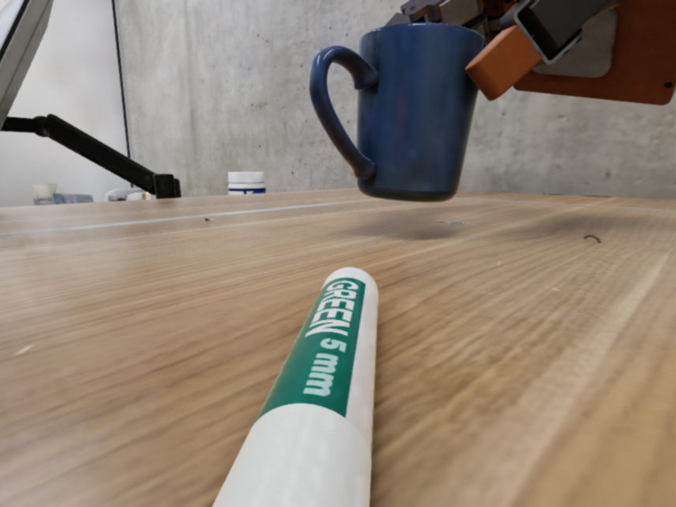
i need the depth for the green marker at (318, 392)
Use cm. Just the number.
5.6
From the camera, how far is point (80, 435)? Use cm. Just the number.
7.4
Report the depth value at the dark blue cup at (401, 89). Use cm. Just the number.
24.1
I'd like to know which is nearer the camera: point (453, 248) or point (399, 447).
point (399, 447)
